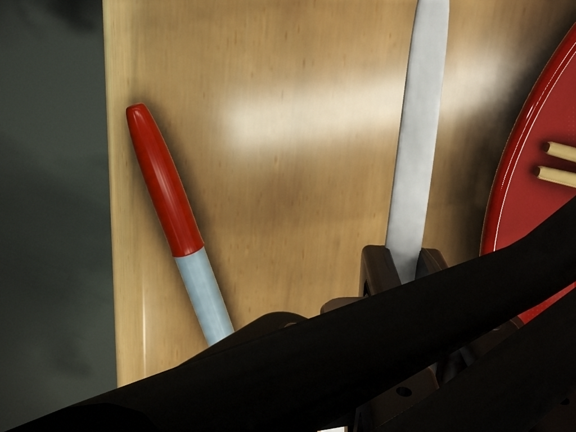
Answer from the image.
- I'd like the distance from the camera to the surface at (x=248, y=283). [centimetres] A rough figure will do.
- The surface at (x=248, y=283) sits about 23cm away.
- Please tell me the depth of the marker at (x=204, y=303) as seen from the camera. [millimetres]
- Around 220mm.
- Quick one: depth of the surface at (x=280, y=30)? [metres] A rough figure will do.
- Estimated at 0.20m.
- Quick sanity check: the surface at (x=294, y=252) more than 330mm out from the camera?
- No.
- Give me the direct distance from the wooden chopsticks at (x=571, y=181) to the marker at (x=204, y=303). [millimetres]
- Best guess: 128mm.
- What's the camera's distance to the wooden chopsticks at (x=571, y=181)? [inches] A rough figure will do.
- Around 7in.
